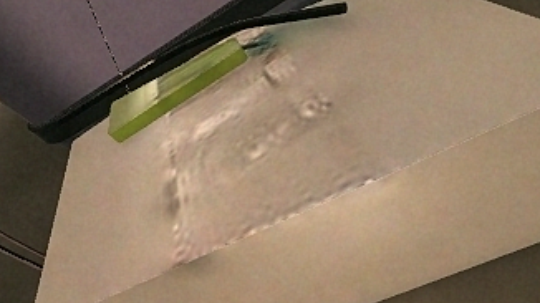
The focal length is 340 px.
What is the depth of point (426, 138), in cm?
16.6
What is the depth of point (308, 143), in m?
0.199
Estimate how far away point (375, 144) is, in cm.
17.7
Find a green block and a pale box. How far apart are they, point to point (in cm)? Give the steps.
Green block: at (146, 111), depth ≈ 29.5 cm
Pale box: at (270, 174), depth ≈ 19.7 cm
Difference across the image ≈ 11.8 cm
Depth difference = 29.5 − 19.7 = 9.8 cm
Distance = √(difference across the image² + depth difference²) = √(11.8² + 9.8²) = 15.3 cm
